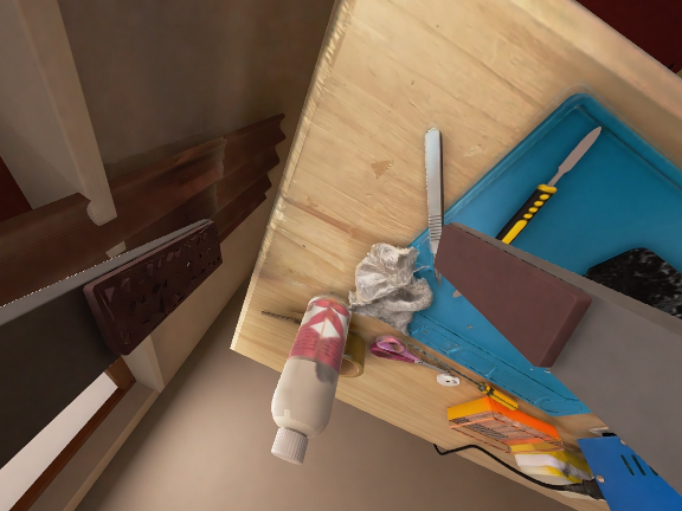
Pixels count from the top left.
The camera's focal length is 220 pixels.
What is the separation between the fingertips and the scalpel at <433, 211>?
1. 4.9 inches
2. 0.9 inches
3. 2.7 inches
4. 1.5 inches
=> 1
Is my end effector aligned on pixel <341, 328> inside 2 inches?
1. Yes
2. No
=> 2
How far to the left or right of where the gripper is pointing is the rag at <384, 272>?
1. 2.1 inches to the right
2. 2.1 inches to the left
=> 1
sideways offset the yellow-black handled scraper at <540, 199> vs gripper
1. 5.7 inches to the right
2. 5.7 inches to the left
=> 1
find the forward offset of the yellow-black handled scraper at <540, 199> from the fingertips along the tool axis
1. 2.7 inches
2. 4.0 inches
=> 1
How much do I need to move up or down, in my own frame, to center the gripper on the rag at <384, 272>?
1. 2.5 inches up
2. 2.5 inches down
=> 2
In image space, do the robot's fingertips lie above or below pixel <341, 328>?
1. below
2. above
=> 2
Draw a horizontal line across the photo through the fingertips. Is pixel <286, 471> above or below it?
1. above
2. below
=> 2
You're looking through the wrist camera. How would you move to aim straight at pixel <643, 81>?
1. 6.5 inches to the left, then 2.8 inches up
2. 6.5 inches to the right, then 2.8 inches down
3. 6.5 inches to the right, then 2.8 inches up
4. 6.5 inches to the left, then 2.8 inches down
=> 3
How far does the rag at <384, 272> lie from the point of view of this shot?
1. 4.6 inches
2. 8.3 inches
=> 2
